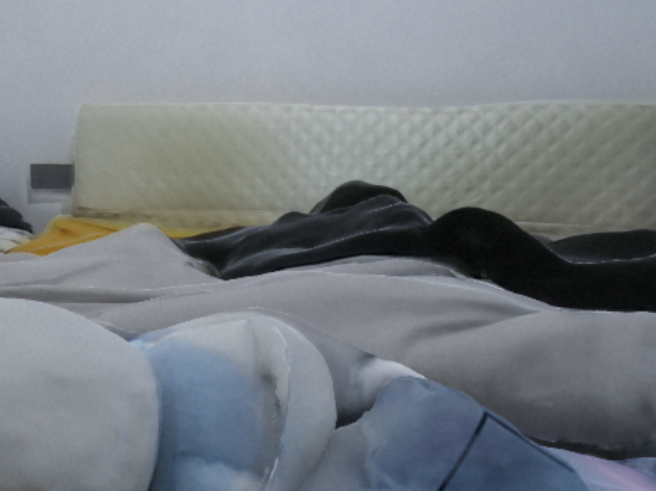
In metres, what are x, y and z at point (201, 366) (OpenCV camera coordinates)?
(-0.049, 0.045, 0.184)

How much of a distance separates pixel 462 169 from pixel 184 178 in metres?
0.786

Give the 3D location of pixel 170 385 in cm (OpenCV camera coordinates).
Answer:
(-5.8, 5.1, 17.6)

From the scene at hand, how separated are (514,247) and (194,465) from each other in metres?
0.486

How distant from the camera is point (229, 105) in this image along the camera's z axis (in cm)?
159.0

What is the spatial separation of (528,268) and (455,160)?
1057 millimetres

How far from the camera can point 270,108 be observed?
159.7cm

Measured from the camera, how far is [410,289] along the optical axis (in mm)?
388

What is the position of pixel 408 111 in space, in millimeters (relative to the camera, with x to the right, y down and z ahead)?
(191, -367, 1632)

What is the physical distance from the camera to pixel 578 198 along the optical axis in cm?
160.4

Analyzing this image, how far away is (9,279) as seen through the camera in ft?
1.756

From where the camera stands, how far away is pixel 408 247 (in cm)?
60.2

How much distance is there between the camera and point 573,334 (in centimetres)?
36.7

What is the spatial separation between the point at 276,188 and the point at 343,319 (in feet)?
4.139

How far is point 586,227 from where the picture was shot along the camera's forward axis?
1.481 m

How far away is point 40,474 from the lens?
104 millimetres

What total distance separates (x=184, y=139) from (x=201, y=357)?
1.477 metres
